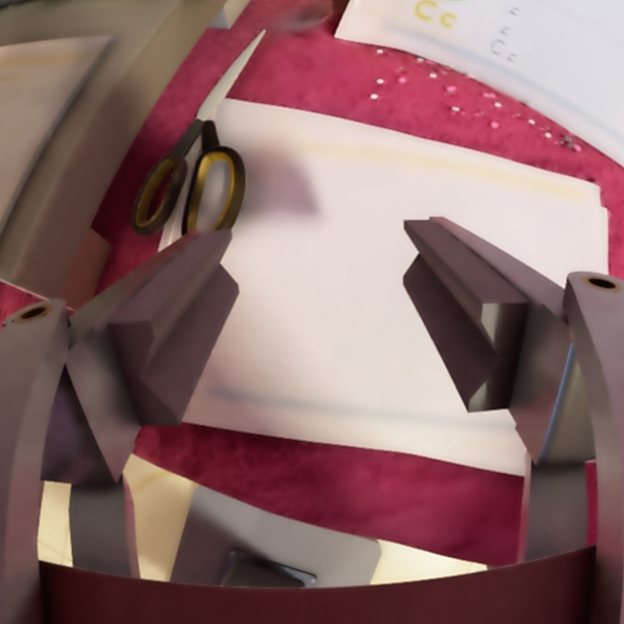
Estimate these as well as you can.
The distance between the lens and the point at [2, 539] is 1.6 centimeters.
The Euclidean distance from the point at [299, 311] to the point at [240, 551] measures 77.6 centimeters.
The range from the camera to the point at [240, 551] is 76.2 centimeters.
